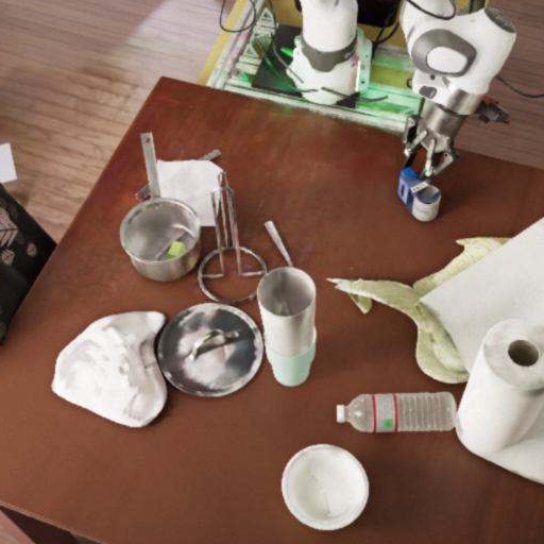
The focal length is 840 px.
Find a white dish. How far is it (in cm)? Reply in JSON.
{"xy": [341, 496], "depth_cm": 137.0}
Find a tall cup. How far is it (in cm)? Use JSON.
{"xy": [284, 325], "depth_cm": 129.3}
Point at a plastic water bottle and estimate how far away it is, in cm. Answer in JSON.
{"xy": [391, 406], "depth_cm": 140.5}
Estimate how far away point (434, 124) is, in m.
1.588
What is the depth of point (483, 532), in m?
1.349
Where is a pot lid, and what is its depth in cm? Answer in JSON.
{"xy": [215, 356], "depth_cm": 153.7}
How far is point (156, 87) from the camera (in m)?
1.917
